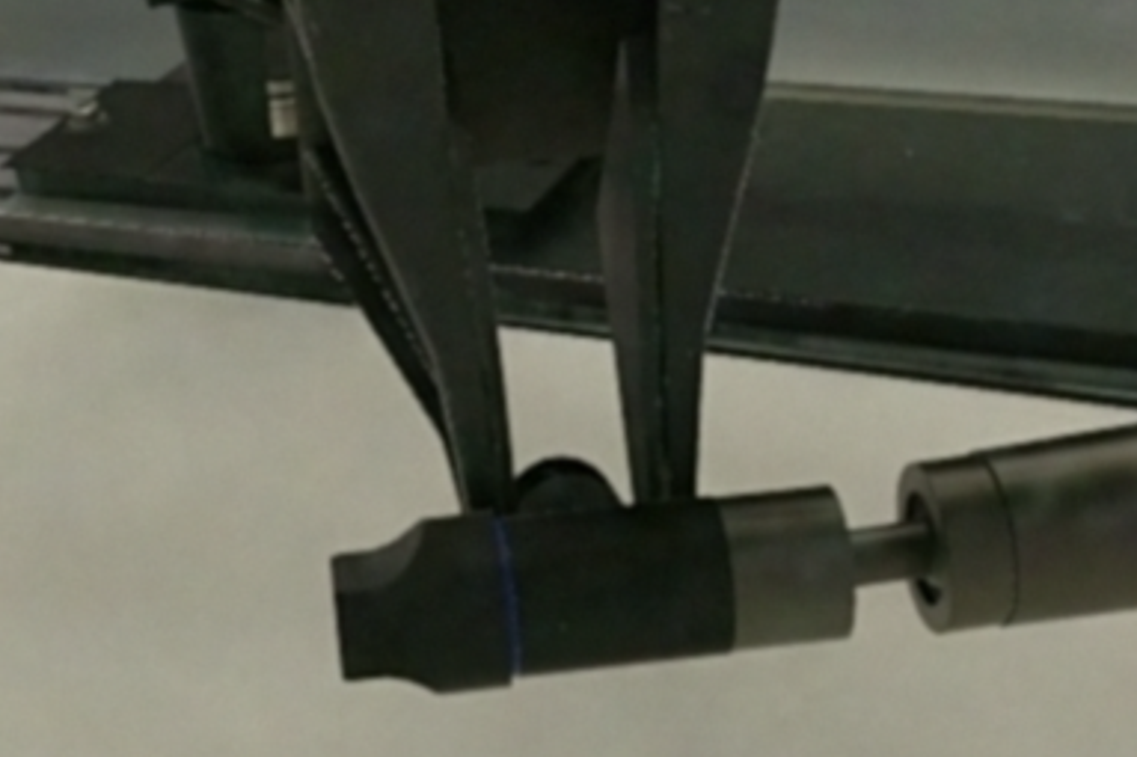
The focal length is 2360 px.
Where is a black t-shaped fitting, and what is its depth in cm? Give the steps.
Pixel: (437, 636)
Edge pixels: (333, 601), (727, 542)
Size in the image = sqrt((727 - 333)**2 + (601 - 542)**2) = 398 px
Actual size ~ 5.8 cm
Distance from the camera = focal length * actual size / size in the image = 2360 * 5.8 / 398 = 34.4 cm
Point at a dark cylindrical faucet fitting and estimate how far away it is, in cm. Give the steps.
Pixel: (998, 553)
Edge pixels: (954, 454), (977, 629)
Size in the image = sqrt((977 - 954)**2 + (629 - 454)**2) = 177 px
Actual size ~ 2.6 cm
Distance from the camera = focal length * actual size / size in the image = 2360 * 2.6 / 177 = 34.7 cm
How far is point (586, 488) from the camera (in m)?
0.377
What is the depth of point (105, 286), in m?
0.733
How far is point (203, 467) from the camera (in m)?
0.631
